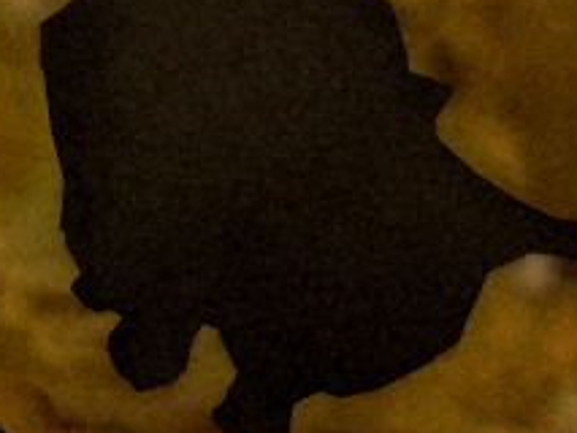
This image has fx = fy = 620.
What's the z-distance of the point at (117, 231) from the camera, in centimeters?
12.1 centimeters
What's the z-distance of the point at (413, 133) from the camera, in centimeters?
11.6 centimeters
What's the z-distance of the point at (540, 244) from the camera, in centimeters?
12.4 centimeters
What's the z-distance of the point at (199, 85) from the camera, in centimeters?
11.0 centimeters
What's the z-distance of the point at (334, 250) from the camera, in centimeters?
12.6 centimeters
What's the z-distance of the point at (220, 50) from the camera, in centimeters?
10.7 centimeters
